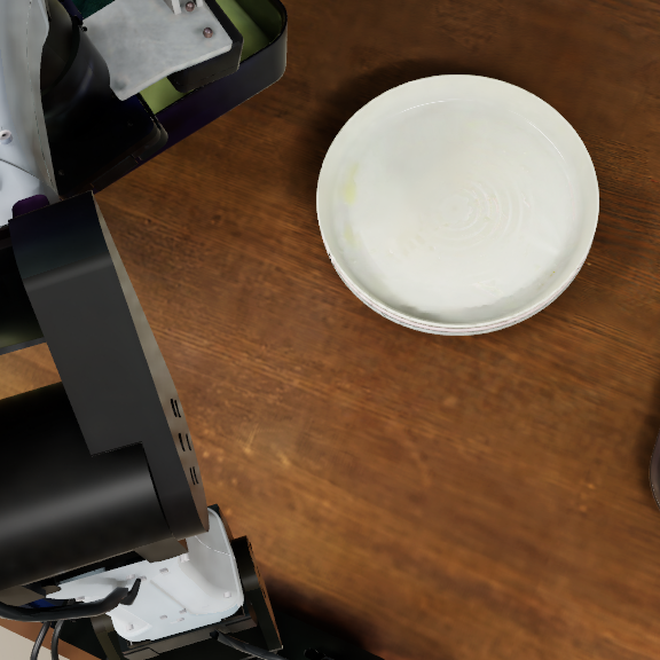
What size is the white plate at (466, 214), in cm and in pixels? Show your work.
True size ≈ 18.5 cm
Opposite edges: (316, 201), (598, 201)
Size in pixels = 598 - 316 = 282 px
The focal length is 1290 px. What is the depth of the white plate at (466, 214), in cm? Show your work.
Depth = focal length * true size / size in pixels = 1290 * 18.5 / 282 = 84.6 cm
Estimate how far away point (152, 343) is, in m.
0.422
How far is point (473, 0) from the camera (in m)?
0.944
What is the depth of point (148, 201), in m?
0.920
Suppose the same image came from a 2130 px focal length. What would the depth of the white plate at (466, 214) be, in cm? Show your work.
Depth = focal length * true size / size in pixels = 2130 * 18.5 / 282 = 139.7 cm
